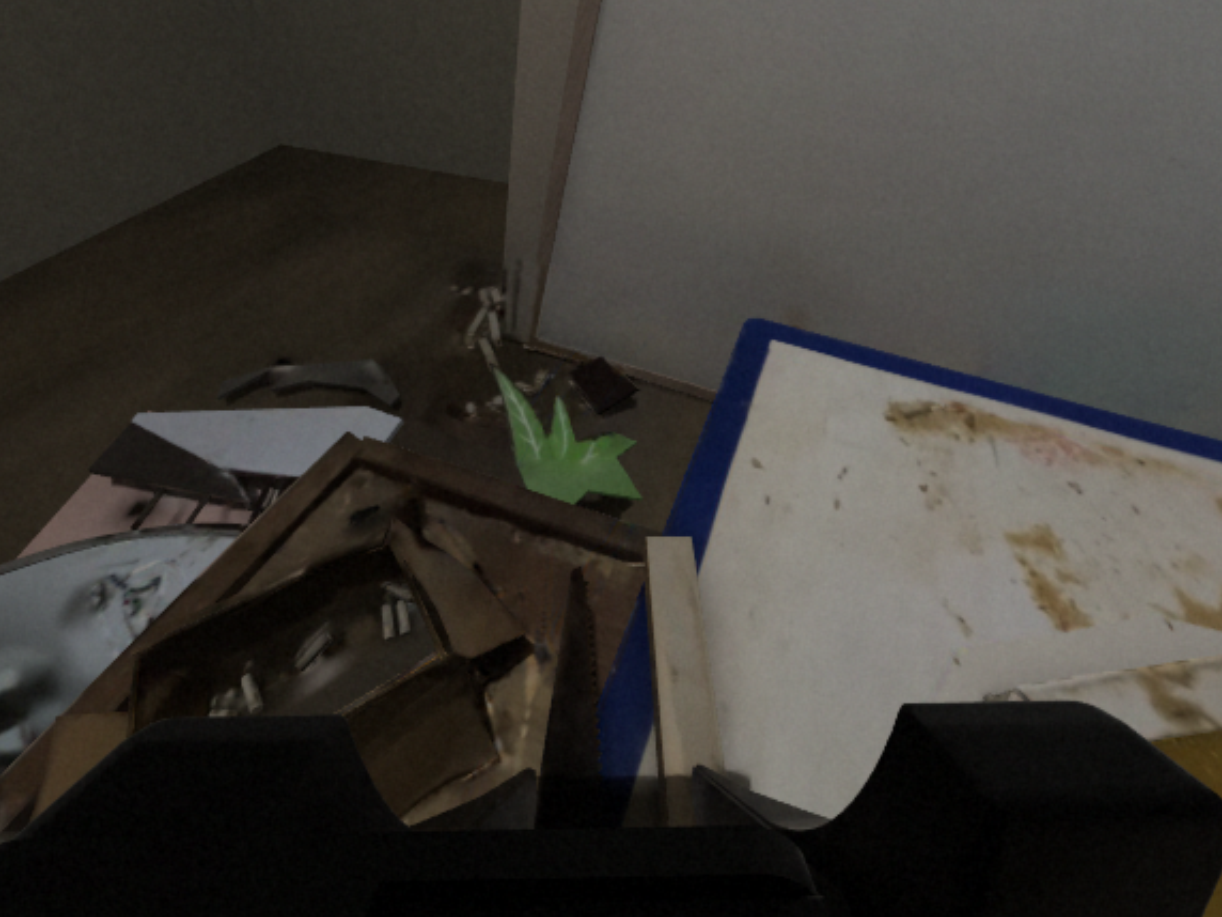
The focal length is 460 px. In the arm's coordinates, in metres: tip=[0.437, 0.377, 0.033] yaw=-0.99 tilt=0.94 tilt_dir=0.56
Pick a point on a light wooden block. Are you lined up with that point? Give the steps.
Light wooden block: pixel (671, 667)
Spot straight below the gripper: (604, 793)
Gap right in the picture ~ 0.033 m
Gap up in the picture ~ 0.047 m
Picture right, in the arm's axes = (cos(yaw), sin(yaw)) = (cos(-0.99), sin(-0.99)) = (0.549, -0.836)
Picture up, in the arm's axes = (-sin(yaw), cos(yaw)) = (0.836, 0.549)
Move = gap right * picture right + gap up * picture up = 0.033 * (0.549, -0.836) + 0.047 * (0.836, 0.549) = (0.057, -0.002) m
New position = tip + move = (0.437, 0.377) + (0.057, -0.002) = (0.494, 0.375) m
Distance to move = sqrt(0.057**2 + (-0.002)**2) = 0.057 m
Lined up (within 0.02 m)? 0.057 >= 0.02, so no
